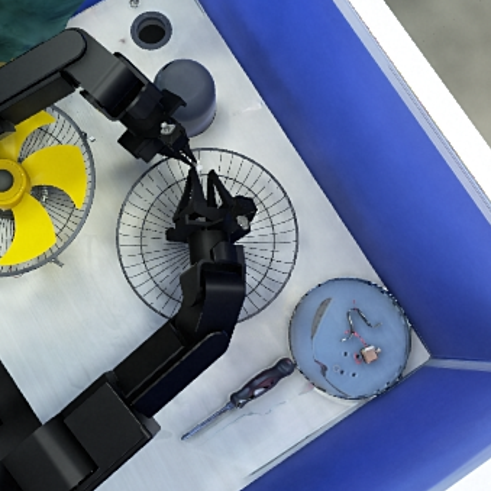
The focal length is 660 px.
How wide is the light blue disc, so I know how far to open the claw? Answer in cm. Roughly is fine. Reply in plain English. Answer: The true width of the light blue disc is 20 cm.
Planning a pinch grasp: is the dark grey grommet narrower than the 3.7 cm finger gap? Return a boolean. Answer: False
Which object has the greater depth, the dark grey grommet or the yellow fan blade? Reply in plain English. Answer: Of the dark grey grommet and the yellow fan blade, the one farther from the camera is the dark grey grommet.
